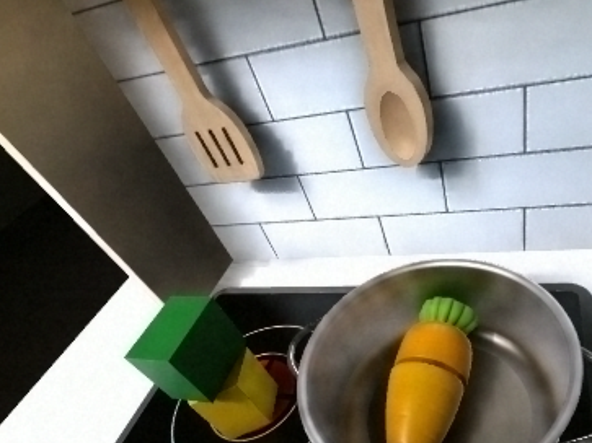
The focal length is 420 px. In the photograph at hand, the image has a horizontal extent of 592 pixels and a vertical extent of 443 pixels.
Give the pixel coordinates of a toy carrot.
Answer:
(418, 430)

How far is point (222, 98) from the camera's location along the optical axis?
11.46 inches

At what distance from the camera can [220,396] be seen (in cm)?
21.3

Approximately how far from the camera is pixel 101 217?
0.965 ft

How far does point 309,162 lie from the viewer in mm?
292

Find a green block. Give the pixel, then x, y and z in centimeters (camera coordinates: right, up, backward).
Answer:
(198,346), at (-4.2, -6.1, -20.4)

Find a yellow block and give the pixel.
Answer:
(234, 406)

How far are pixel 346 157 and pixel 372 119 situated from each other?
1.84 inches

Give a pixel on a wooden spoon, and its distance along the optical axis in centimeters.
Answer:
(390,93), 21.7 centimeters

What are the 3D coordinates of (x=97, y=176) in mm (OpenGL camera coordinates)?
(-110, 20, -296)

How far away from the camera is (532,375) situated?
0.598 ft

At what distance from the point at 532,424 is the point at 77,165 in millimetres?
287

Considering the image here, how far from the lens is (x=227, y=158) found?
0.292 meters

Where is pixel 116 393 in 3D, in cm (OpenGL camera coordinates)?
(-11.7, -12.4, -30.8)

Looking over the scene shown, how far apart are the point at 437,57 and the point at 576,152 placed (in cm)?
9.1

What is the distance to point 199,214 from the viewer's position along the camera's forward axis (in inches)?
14.29

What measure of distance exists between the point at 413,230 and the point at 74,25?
231 mm

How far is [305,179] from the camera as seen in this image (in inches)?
11.90
